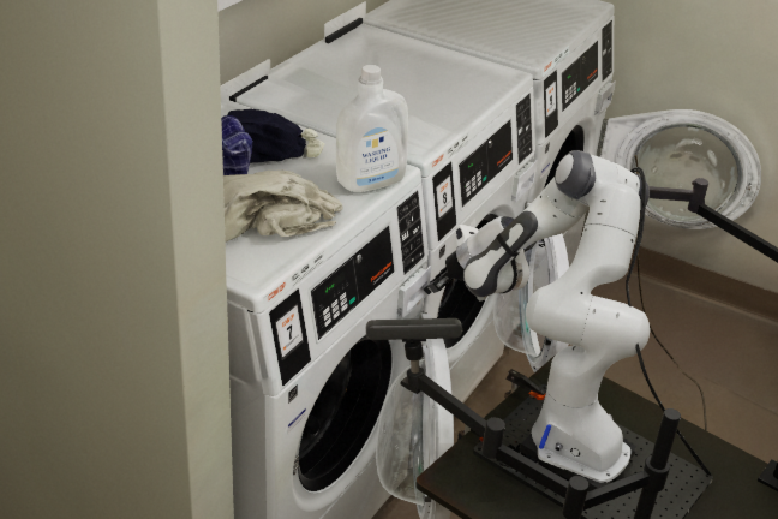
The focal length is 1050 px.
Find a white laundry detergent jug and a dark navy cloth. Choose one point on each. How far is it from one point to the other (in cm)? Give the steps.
White laundry detergent jug: pixel (369, 168), depth ~ 249.1 cm
Dark navy cloth: pixel (269, 139), depth ~ 257.4 cm
Offset in the image plane ~ 26.1 cm
Depth offset = 257.4 - 249.1 = 8.3 cm
Total distance = sqrt(offset in the image plane**2 + depth offset**2) = sqrt(26.1**2 + 8.3**2) = 27.4 cm
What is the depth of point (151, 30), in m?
1.61
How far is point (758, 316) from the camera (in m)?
4.17
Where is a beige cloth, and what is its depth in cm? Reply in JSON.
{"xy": [300, 201], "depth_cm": 238.2}
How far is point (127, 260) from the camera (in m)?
1.92
